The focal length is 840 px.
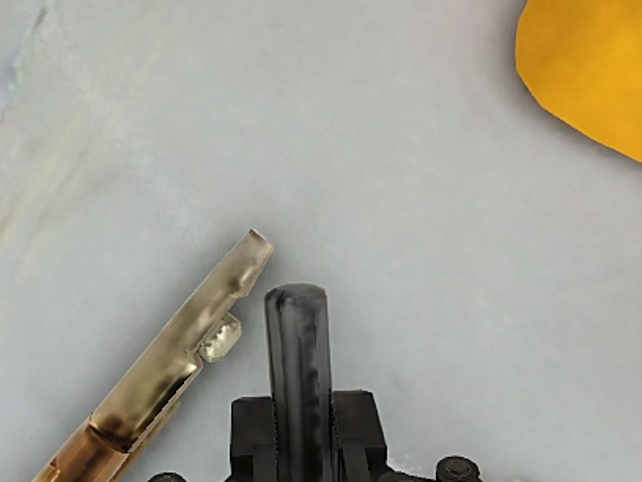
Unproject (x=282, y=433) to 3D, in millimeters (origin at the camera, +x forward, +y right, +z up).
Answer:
(174, -8, -40)

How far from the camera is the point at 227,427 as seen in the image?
217mm

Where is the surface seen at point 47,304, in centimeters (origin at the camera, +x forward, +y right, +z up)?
(21.2, -7.1, -1.7)

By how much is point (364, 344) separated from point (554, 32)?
87mm

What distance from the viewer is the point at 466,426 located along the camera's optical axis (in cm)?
22.0

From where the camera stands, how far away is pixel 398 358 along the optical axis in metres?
0.22

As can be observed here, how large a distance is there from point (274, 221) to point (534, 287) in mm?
67

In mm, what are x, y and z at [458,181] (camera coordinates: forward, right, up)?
(217, 34, 15)

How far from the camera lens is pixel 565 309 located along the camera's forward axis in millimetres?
220

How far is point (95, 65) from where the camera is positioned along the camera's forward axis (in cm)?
20.9

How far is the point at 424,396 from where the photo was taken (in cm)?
21.9

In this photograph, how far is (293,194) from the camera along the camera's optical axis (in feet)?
0.70

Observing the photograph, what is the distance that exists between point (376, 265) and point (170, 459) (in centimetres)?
7.3

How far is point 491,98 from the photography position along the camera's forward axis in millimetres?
216

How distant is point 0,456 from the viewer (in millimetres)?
213
